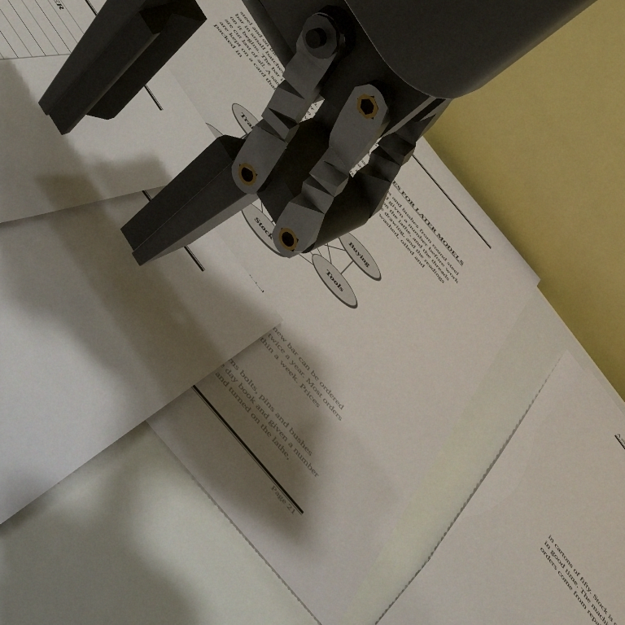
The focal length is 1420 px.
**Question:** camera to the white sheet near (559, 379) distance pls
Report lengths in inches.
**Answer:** 24.6 inches

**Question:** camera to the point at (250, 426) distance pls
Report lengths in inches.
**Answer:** 17.6 inches

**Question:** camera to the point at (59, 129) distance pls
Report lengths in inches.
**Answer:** 16.3 inches

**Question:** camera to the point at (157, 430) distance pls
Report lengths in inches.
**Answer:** 16.3 inches

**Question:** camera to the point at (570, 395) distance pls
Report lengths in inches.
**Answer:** 24.5 inches

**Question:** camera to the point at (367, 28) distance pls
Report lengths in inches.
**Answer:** 12.6 inches

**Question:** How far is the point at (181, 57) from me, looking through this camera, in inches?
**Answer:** 21.5 inches

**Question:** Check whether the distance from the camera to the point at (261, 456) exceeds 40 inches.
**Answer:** no

